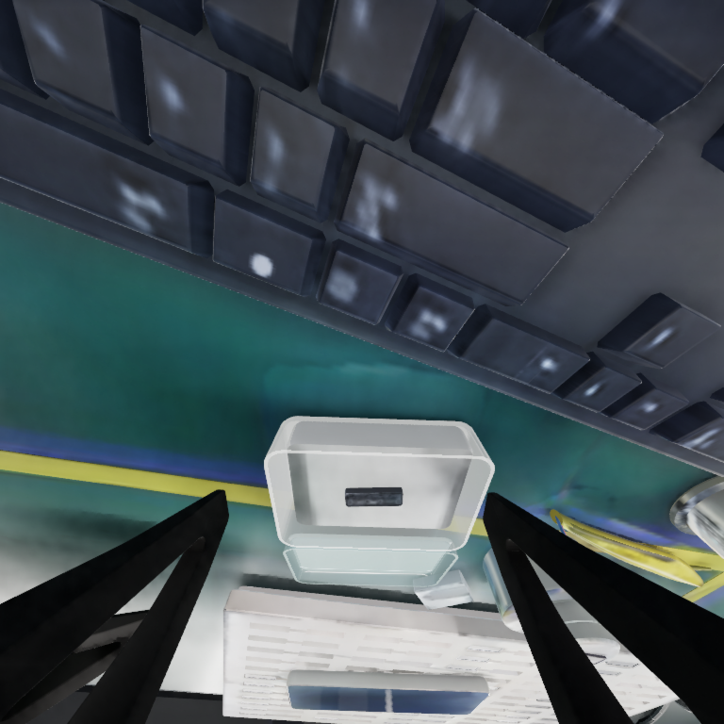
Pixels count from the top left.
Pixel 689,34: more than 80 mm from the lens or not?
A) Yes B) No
B) No
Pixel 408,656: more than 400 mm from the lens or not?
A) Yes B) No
B) No
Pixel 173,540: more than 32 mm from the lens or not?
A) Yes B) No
A) Yes
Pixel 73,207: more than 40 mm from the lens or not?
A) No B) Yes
B) Yes
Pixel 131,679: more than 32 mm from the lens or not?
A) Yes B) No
A) Yes
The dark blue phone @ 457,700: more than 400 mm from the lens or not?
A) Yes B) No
B) No
